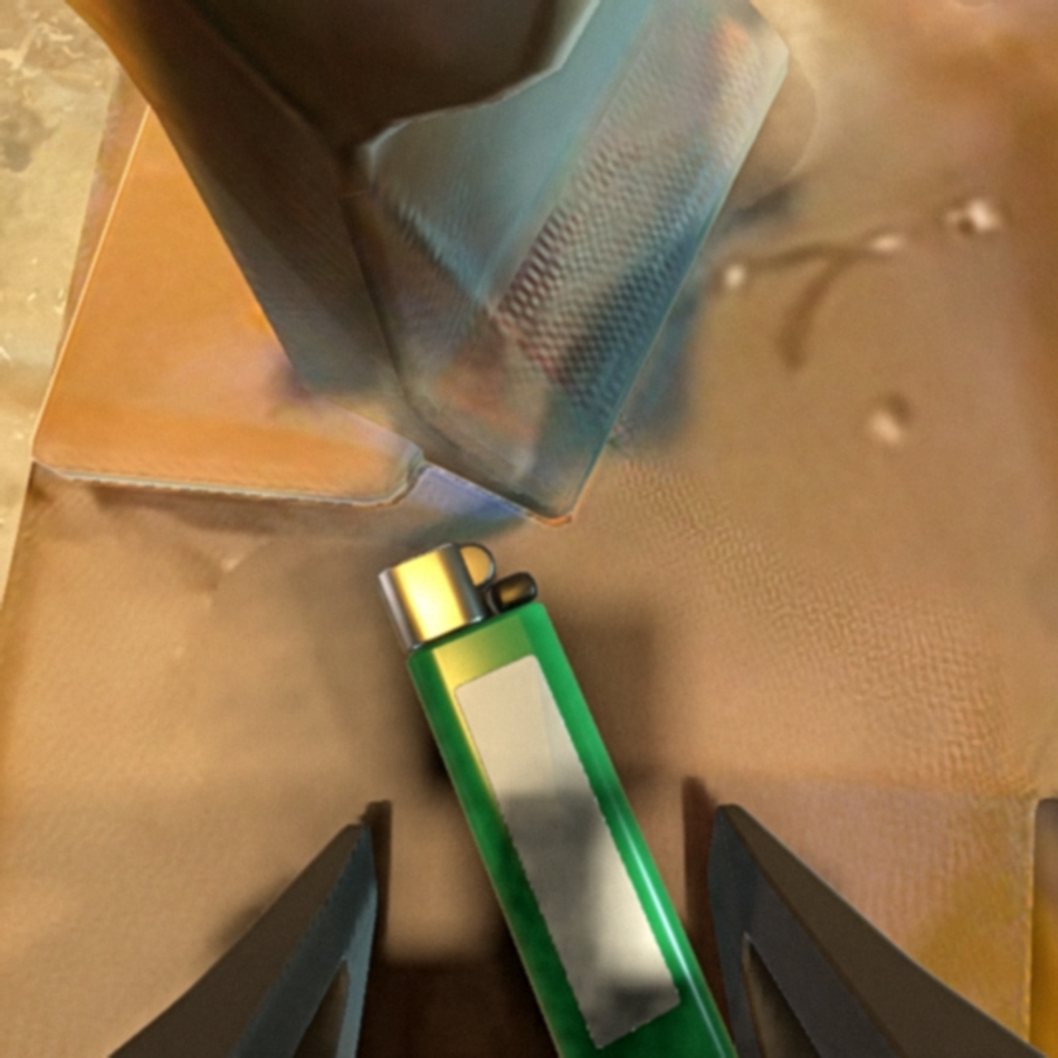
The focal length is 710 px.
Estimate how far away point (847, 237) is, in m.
0.140
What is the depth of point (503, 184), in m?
0.086
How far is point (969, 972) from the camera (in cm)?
11.2
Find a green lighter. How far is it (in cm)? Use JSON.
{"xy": [594, 1000], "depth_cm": 9.4}
